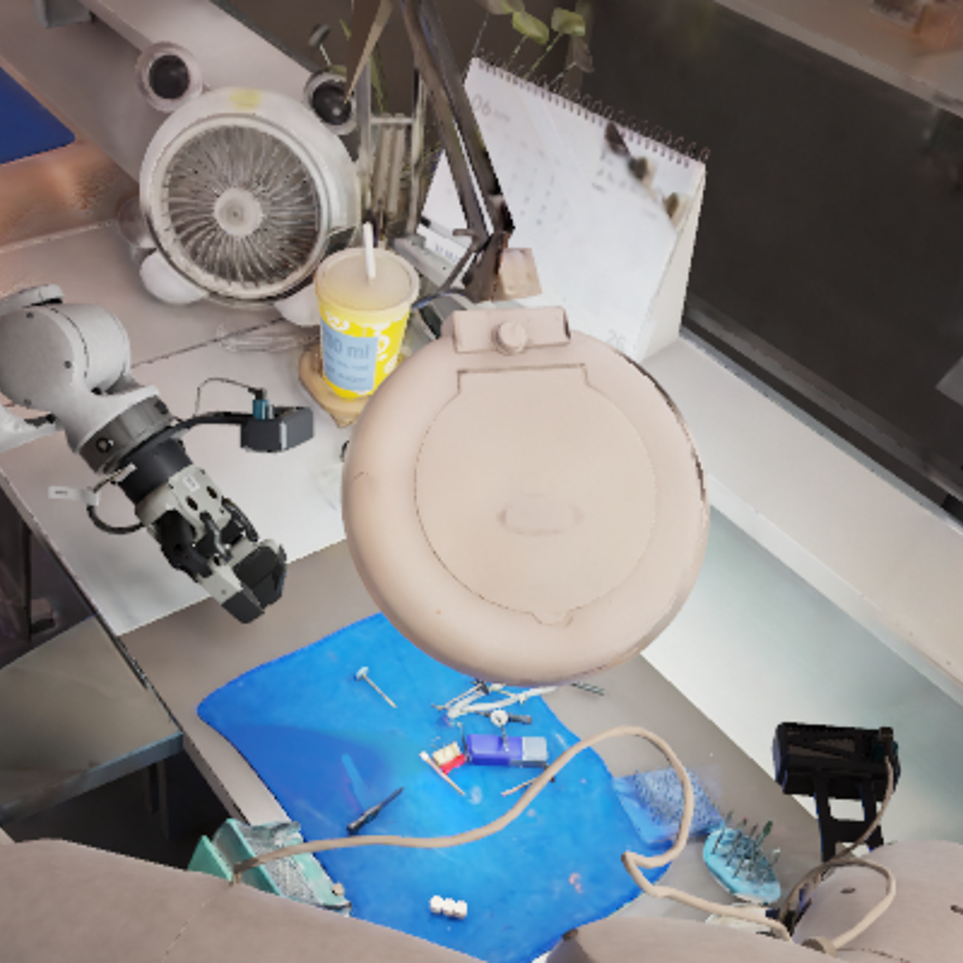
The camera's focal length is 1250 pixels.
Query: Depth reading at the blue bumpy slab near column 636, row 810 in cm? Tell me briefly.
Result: Close to 93.9 centimetres.
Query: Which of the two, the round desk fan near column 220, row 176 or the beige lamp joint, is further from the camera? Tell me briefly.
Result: Farther: the round desk fan
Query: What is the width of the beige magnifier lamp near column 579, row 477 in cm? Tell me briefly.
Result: 22.4 centimetres or so.
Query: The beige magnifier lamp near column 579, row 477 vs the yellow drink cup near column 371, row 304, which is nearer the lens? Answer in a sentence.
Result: The beige magnifier lamp is the nearer one.
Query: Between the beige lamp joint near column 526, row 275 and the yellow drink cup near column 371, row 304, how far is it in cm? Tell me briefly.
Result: About 38.6 centimetres.
